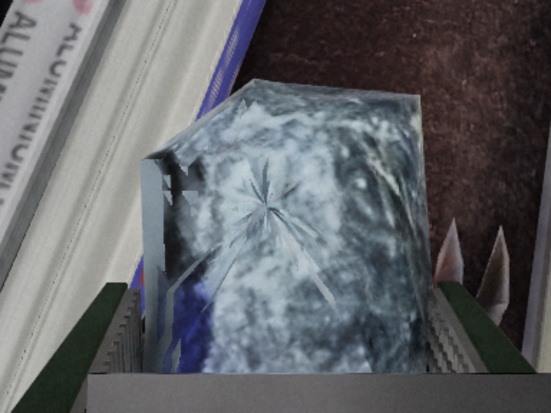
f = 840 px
Prompt: Tell me how far into the scene the tin snips at column 500, row 267 sits, measured from the camera. Use mm. Answer in a sentence.
Response: The distance between the lens and the tin snips at column 500, row 267 is 352 mm.

Prompt: What is the distance between the camera and the spot at pixel column 393, row 352? Use mm. Answer in a sentence.
Response: The distance between the camera and the spot at pixel column 393, row 352 comes out to 173 mm.

Prompt: What is the distance between the spot at pixel column 355, row 320 and the tin snips at column 500, row 267, measured point to point? Use mm. Answer in a sentence.
Response: The spot at pixel column 355, row 320 and the tin snips at column 500, row 267 are 199 mm apart.

Prompt: For this image, determine the depth of the spot at pixel column 355, row 320. Use mm. Answer in a sentence.
Response: From the viewpoint of this photo, the spot at pixel column 355, row 320 is 168 mm away.

Prompt: Figure out whether the spot at pixel column 82, row 327 or the spot at pixel column 217, row 39 is nearer the camera. Answer in a sentence.
Response: Comparing the spot at pixel column 217, row 39 and the spot at pixel column 82, row 327, the smaller distance from the camera belongs to the spot at pixel column 82, row 327.

Prompt: How far does the camera sit from the spot at pixel column 168, row 169? Use mm. Answer in a sentence.
Response: The spot at pixel column 168, row 169 is at a depth of 187 mm.

Prompt: the depth at the spot at pixel column 82, row 82? Use mm. Answer in a sentence.
Response: The range from the camera to the spot at pixel column 82, row 82 is 358 mm.

